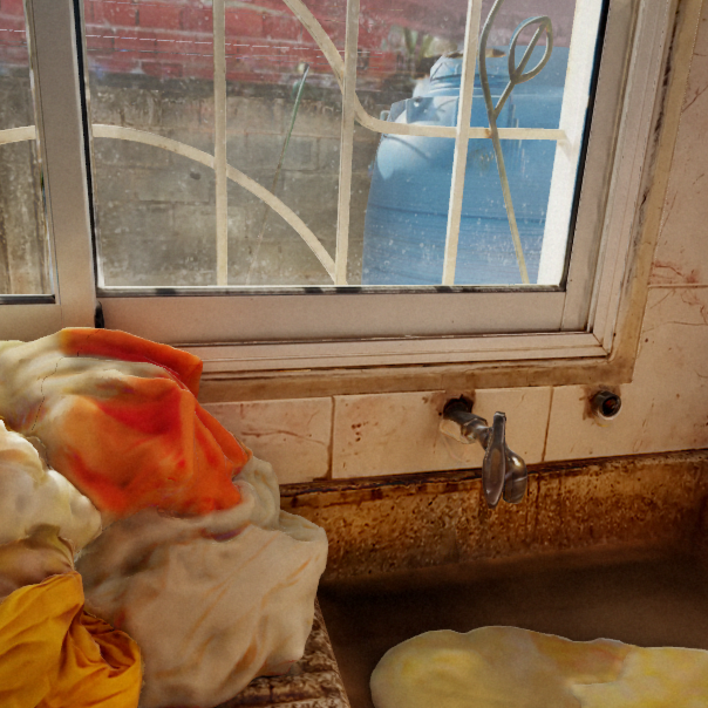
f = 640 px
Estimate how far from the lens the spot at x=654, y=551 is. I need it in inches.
~31.2 inches
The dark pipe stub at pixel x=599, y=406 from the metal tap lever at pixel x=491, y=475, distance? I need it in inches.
~8.6 inches
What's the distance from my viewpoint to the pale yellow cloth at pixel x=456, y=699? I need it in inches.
~21.2 inches
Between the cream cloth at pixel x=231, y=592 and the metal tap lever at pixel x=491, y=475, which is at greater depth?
the metal tap lever
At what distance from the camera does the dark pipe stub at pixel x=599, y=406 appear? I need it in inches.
~29.5 inches
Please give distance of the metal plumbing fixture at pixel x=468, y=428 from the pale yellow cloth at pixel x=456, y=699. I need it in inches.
~10.0 inches
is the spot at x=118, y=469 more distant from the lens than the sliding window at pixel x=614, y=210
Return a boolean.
false
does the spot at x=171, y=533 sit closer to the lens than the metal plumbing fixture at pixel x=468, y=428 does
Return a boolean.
true
